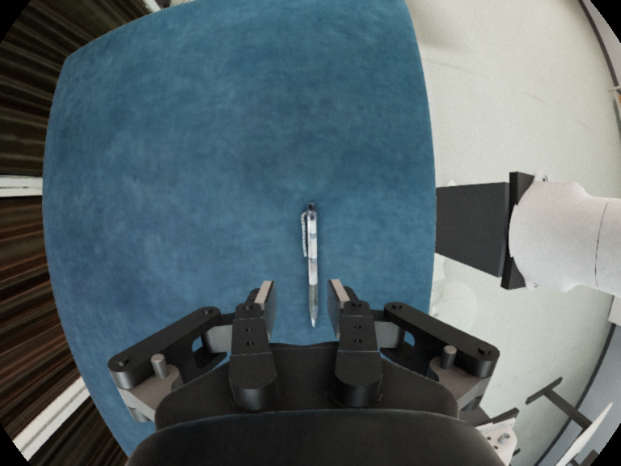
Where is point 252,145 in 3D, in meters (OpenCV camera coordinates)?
(-0.063, -0.096, 0.258)

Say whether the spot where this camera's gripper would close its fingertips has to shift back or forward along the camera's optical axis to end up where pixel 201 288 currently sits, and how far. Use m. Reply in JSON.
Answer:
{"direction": "forward", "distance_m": 0.123}

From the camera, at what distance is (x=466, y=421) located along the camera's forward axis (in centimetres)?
37.1

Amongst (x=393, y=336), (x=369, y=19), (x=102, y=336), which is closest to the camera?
(x=393, y=336)

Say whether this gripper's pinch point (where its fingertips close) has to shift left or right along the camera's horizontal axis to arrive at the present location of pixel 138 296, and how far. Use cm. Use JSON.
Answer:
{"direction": "left", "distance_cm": 22.3}

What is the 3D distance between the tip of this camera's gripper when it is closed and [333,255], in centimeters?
13.0

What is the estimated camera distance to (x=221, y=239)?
0.880 feet

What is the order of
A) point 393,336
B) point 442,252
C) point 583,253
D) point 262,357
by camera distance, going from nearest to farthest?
point 262,357
point 393,336
point 583,253
point 442,252

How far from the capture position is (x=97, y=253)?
262mm

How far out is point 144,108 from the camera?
244mm

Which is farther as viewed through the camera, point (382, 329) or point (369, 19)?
point (369, 19)

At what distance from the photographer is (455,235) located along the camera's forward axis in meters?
0.416

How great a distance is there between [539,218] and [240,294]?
15.33 inches

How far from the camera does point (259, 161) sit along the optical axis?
26.0 centimetres

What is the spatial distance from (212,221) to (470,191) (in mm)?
402

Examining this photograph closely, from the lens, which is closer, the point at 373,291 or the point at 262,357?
the point at 262,357

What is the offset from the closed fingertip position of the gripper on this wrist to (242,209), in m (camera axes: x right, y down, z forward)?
(-0.068, -0.065, 0.115)

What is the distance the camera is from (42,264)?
0.364 meters

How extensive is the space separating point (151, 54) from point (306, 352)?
390 millimetres

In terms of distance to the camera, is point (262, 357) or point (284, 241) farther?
point (284, 241)

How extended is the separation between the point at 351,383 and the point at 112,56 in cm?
46.7

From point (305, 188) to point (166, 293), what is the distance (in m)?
0.214

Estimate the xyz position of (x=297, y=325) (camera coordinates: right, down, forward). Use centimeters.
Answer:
(-1.6, 11.0, 28.4)

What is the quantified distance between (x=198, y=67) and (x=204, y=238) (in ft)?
0.698

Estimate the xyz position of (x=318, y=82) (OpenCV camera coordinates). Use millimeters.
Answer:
(10, -173, 252)

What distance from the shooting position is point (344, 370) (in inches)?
2.18

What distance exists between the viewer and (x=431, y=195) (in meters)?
0.273
